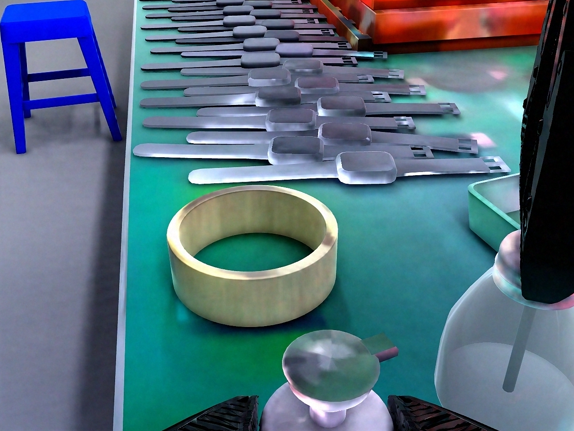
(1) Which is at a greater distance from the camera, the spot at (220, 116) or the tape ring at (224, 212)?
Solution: the spot at (220, 116)
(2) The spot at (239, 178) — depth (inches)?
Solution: 17.7in
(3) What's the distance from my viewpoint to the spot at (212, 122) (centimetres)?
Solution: 53.8cm
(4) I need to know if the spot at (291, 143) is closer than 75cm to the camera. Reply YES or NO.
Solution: YES
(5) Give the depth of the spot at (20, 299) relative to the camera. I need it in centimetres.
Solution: 147.9cm
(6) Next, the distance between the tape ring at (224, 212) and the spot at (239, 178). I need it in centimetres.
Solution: 7.7cm
